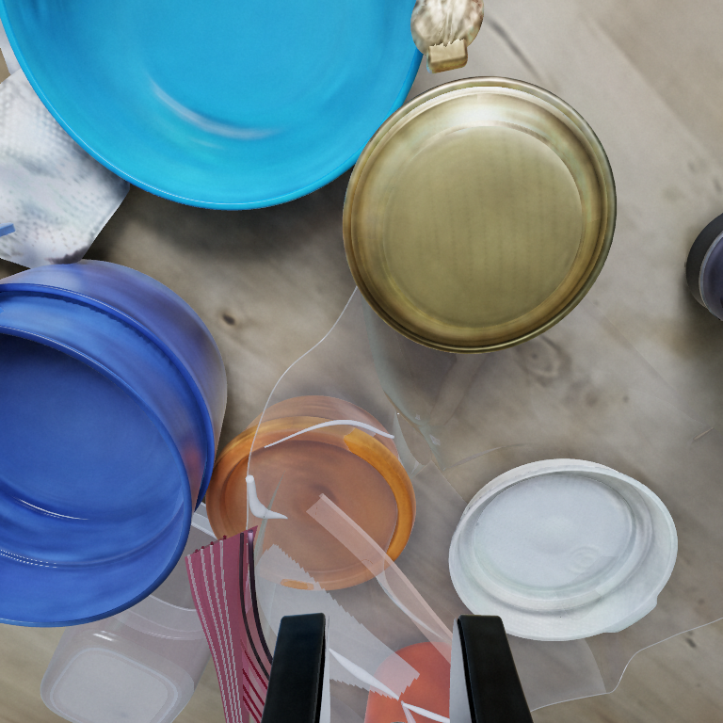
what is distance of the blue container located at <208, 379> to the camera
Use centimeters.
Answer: 22.0 cm
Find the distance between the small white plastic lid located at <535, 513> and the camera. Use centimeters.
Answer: 28.1 cm
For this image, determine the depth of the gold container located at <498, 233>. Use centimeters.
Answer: 16.6 cm
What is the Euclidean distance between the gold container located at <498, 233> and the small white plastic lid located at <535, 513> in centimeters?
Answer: 15.9 cm
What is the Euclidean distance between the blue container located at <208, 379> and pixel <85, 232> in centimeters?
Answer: 6.6 cm
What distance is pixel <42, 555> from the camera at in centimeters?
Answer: 22.9 cm
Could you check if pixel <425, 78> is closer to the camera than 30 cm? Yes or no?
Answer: Yes
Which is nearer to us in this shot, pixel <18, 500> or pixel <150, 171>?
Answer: Pixel <150, 171>
